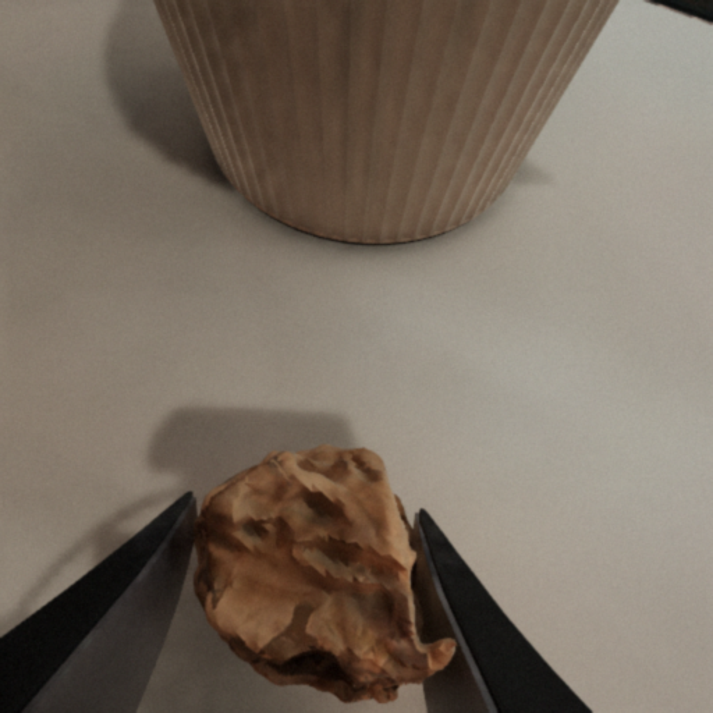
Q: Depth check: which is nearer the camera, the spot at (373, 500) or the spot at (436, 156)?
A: spot at (373, 500)
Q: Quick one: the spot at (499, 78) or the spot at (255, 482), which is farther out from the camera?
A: spot at (499, 78)
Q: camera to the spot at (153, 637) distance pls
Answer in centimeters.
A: 8.0
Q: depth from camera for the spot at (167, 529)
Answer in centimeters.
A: 8.6
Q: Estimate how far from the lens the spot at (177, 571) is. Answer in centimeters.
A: 8.9
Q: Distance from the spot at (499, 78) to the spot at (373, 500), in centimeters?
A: 14.8
